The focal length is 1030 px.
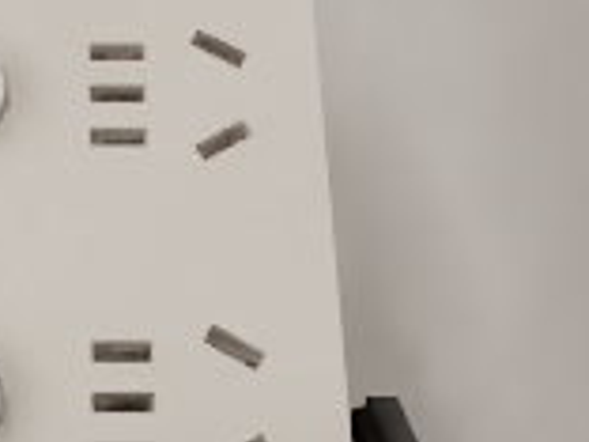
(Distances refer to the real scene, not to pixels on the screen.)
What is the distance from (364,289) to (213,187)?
13.2 cm

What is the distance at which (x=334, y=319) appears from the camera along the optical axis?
0.447ft

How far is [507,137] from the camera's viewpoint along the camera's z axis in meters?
0.250

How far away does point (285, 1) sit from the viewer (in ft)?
0.489

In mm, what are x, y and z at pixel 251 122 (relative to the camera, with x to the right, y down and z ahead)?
(-6, -13, 142)

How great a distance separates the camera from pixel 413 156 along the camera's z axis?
0.265 meters

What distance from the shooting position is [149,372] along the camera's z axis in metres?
0.129

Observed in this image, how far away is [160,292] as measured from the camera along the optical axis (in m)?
0.132

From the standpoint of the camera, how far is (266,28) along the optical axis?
0.147 metres

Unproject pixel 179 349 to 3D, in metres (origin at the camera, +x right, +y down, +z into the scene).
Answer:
(-0.015, 0.016, 0.131)

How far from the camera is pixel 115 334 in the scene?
0.129 m
